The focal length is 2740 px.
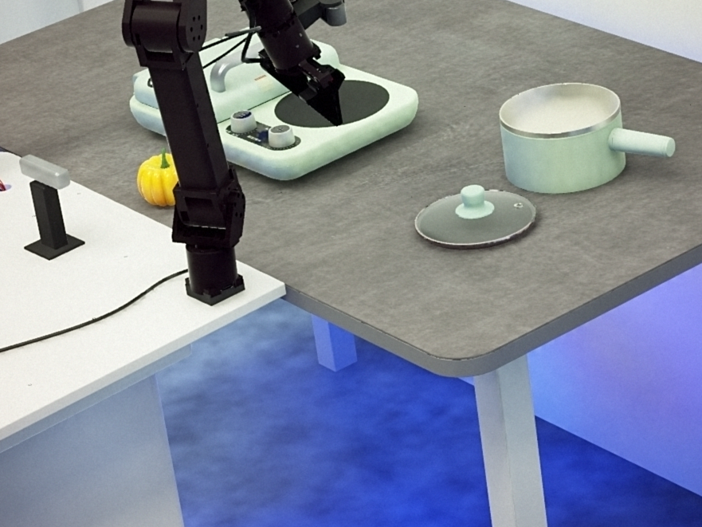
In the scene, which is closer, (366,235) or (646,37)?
(366,235)

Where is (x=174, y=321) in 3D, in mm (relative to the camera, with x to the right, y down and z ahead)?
(-217, 72, 3383)

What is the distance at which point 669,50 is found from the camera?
12.917 feet

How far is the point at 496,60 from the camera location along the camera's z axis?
3.988 m

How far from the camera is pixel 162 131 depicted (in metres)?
3.843

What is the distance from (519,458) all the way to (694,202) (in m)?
0.405

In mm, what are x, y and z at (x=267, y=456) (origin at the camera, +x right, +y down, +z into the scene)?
(-139, 321, 4572)

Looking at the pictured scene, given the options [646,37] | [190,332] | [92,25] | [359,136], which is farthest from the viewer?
[92,25]

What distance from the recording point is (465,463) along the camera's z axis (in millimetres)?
4467

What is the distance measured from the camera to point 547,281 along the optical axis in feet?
10.986

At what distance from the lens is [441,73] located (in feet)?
13.024

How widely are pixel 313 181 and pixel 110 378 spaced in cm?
53.2

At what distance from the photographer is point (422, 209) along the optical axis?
357.5 centimetres

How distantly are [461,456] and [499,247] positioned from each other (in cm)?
109.5

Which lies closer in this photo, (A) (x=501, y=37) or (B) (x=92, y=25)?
(A) (x=501, y=37)

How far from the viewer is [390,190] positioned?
364.0cm

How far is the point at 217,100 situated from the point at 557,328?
0.724 meters

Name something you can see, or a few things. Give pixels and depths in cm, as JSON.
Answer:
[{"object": "clear lid", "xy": [454, 216], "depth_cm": 349.8}, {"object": "green small pot", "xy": [551, 151], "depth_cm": 353.4}]
